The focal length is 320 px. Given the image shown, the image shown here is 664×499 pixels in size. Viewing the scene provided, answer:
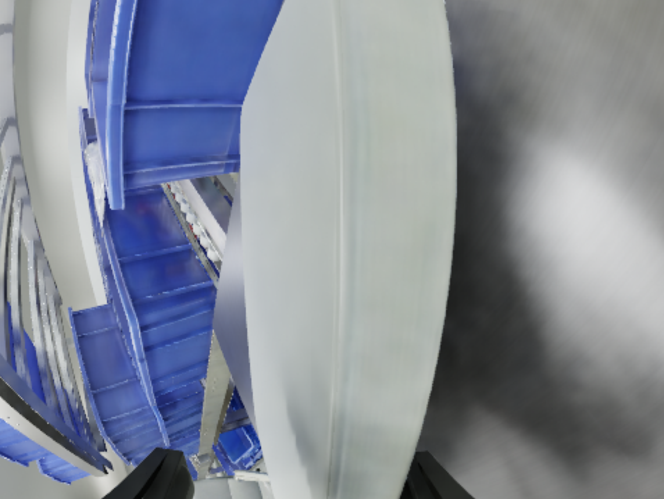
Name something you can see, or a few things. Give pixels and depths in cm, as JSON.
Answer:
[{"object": "blue bin", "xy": [107, 401], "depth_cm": 66.1}, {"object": "grey tray", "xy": [322, 71], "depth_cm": 6.1}]

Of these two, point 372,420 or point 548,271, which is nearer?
point 372,420

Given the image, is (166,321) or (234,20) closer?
(234,20)

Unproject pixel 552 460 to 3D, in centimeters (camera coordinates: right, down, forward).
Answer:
(10.0, 9.1, 9.7)

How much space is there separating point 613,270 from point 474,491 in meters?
0.132

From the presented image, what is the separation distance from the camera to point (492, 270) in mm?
124

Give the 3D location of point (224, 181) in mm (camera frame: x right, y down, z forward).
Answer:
(-446, -287, 1267)

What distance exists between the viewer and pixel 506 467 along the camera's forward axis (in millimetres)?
115

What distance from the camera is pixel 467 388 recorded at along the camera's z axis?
13.6 centimetres

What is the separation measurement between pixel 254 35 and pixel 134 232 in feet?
1.488

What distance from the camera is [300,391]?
9.7 centimetres

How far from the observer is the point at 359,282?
6.2cm

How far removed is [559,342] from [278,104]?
0.452 ft

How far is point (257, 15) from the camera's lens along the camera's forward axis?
0.241 metres

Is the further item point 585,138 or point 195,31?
point 195,31

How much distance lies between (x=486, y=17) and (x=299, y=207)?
0.119 metres

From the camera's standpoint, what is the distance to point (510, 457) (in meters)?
0.114

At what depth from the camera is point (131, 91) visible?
0.215m
